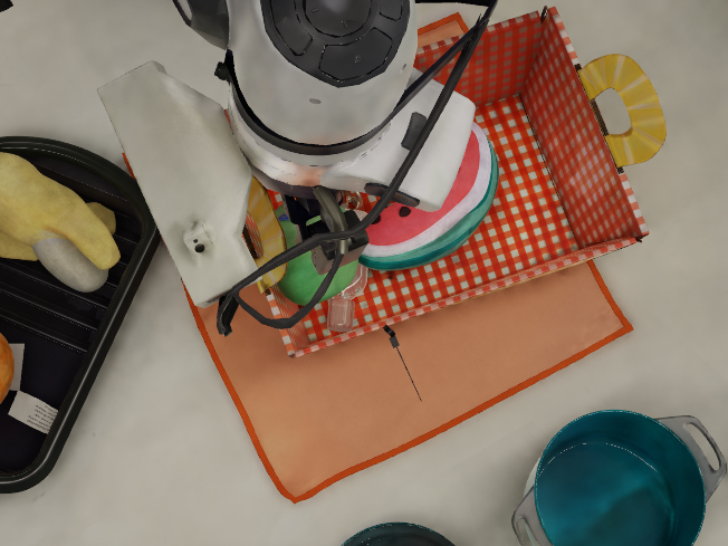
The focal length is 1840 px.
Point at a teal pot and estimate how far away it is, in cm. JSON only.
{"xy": [638, 465], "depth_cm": 129.6}
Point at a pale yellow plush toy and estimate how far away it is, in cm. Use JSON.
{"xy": [75, 240], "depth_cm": 127.4}
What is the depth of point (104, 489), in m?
1.290
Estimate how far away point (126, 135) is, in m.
0.997
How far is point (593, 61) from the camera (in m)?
1.269
